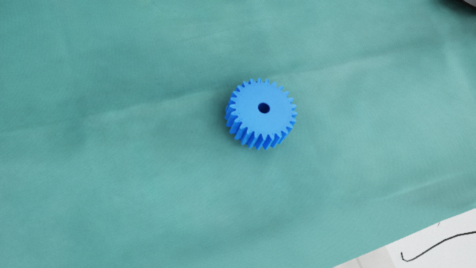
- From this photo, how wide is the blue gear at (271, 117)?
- Just about 0.079 m.
